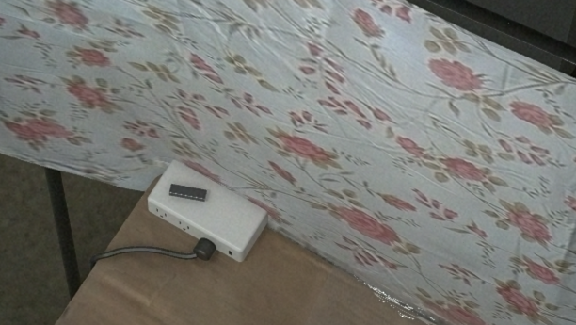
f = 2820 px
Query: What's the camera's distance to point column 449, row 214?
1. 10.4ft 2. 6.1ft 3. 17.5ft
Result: 1
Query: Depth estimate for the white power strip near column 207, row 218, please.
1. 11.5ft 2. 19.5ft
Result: 1
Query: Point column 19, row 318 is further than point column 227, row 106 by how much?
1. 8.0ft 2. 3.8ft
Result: 2
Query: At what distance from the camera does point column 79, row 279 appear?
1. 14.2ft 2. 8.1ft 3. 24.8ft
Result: 1
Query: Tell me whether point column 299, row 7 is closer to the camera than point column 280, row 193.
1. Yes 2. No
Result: 1
